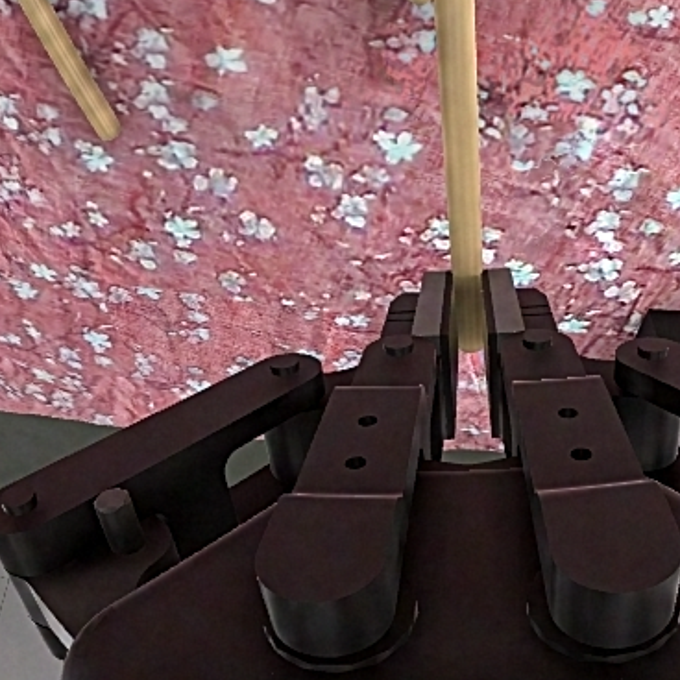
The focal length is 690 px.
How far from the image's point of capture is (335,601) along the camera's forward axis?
56 mm

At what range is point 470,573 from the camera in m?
0.068

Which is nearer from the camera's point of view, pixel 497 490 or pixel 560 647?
pixel 560 647

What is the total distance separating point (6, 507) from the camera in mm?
81

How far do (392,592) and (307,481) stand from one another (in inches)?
0.70

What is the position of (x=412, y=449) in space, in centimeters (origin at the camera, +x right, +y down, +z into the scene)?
(0.8, 1.3, 8.1)

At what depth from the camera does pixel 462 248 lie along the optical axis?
0.461 ft

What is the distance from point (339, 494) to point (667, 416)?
58 millimetres

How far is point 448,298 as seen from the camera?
0.135 m

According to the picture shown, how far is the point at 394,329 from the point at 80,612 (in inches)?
3.16

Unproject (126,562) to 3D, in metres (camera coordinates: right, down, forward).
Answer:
(-0.028, 0.029, 0.084)

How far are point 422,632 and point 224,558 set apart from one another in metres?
0.024

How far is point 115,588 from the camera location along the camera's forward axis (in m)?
0.080

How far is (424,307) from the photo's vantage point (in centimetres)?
13.3

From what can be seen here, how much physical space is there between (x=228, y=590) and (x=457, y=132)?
8.9 centimetres

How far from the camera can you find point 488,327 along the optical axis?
12.1 cm

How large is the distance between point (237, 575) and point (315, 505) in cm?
1.3

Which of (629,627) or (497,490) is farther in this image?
(497,490)

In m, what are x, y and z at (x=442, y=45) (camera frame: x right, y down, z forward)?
(0.017, -0.050, 0.110)

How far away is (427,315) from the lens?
5.08 inches
